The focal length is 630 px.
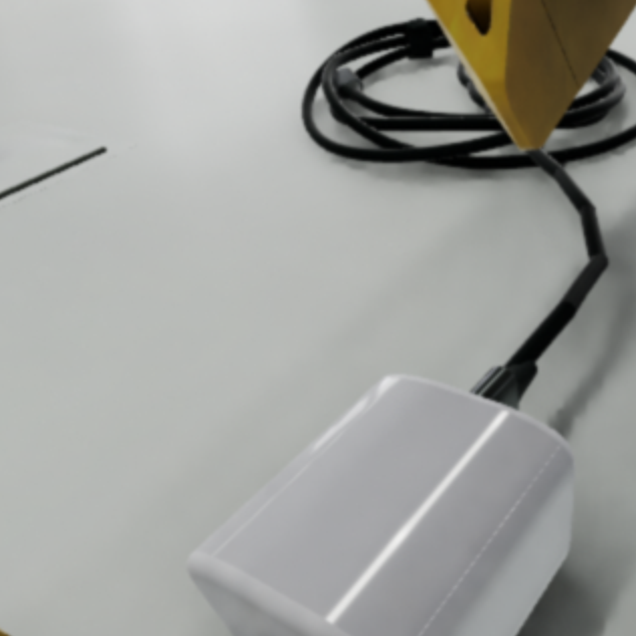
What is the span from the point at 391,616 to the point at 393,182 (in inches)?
7.84

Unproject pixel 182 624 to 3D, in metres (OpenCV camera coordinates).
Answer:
(-0.024, 0.053, 0.107)

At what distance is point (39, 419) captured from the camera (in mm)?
167

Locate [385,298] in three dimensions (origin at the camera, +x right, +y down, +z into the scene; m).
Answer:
(0.020, -0.004, 0.182)

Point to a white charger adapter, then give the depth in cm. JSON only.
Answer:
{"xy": [455, 536], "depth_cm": 6.9}

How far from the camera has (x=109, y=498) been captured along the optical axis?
0.138 meters

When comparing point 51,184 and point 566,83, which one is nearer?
point 566,83

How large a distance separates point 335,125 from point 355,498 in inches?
9.63

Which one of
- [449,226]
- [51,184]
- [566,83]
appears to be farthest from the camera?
[51,184]

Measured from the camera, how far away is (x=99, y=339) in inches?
7.58

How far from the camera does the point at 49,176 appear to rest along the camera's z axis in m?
0.302

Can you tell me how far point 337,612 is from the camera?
64 mm

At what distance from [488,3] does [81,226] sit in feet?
0.585

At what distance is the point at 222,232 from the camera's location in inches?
9.23

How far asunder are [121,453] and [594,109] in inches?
7.77

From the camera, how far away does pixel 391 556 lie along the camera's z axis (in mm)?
68

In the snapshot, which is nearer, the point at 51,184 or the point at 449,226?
the point at 449,226

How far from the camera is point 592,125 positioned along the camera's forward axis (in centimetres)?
25.7
